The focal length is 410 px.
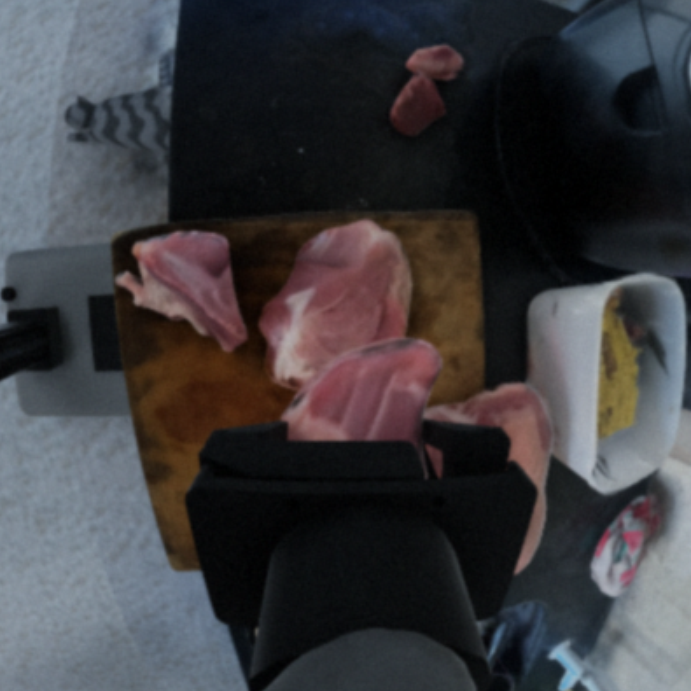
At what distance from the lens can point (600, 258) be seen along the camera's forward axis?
0.337 metres

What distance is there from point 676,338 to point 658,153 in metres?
0.178

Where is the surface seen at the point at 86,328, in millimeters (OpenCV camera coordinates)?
(-672, -36, 925)

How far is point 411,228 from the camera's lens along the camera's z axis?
311mm

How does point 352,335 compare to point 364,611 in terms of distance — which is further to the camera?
point 352,335

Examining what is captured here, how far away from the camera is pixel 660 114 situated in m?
0.201

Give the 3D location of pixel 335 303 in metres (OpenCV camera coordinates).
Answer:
(-0.007, -0.028, 0.275)

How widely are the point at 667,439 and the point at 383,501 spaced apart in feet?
1.227

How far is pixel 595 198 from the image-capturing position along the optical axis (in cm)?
28.4

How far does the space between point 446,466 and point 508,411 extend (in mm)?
203

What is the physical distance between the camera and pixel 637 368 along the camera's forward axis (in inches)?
13.00

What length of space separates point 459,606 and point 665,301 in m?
0.364

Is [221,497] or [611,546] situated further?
[611,546]

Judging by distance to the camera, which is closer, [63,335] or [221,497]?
[221,497]

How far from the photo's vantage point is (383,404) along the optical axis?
0.181 meters

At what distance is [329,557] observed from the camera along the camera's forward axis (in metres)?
0.089

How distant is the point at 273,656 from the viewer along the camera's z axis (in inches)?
2.61

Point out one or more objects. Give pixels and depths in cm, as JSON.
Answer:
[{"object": "black air fryer", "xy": [648, 116], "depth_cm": 21.8}, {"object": "long meat chunk", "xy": [189, 282], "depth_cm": 24.3}]
